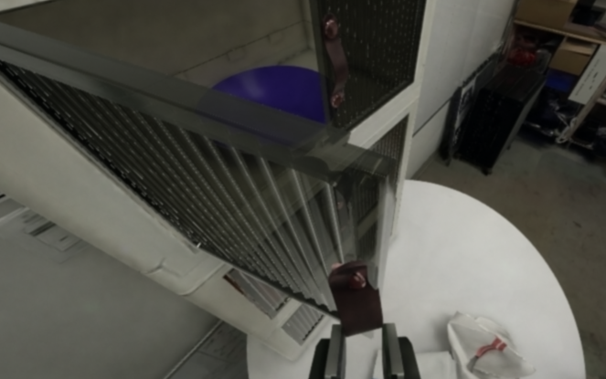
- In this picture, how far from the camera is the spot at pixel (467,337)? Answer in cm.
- About 57.9 cm.
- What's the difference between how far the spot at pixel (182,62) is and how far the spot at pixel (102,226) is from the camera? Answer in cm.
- About 26.2 cm.
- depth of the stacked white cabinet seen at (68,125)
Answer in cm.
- About 18.5 cm.
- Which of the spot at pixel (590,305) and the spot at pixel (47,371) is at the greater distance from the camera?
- The spot at pixel (590,305).
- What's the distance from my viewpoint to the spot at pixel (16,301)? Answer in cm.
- About 56.9 cm.
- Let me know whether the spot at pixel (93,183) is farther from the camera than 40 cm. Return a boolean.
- False
